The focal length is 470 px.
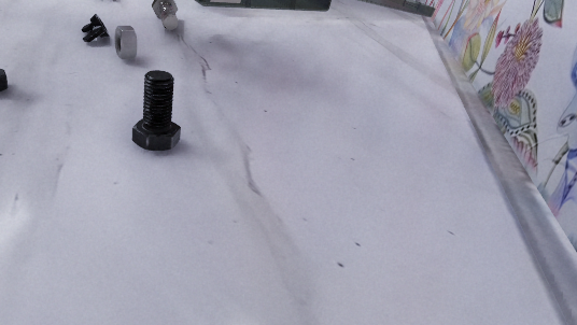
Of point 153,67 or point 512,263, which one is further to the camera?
point 153,67

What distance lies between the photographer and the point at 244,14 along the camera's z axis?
1.872 ft

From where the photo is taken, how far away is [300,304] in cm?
17.8

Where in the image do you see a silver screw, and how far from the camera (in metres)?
[163,1], 0.477 metres

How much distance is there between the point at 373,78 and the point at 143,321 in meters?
0.332

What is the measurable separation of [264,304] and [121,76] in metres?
0.226

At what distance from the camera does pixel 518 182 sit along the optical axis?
13.73 inches

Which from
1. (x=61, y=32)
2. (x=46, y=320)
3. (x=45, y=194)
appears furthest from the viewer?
(x=61, y=32)

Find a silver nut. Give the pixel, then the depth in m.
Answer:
[124, 43], 0.355 m

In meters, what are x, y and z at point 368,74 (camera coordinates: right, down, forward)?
(0.074, -0.082, 0.443)

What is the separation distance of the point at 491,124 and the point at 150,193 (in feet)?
1.121

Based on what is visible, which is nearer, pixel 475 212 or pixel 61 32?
pixel 475 212

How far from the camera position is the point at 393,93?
0.409 metres

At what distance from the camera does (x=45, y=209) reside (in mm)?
197

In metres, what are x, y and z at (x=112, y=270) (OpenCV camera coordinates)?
(-0.065, 0.040, 0.175)

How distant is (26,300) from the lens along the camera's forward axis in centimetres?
15.6

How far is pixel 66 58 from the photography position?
348 mm

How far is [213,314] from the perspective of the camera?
0.166m

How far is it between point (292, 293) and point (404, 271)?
5.3 centimetres
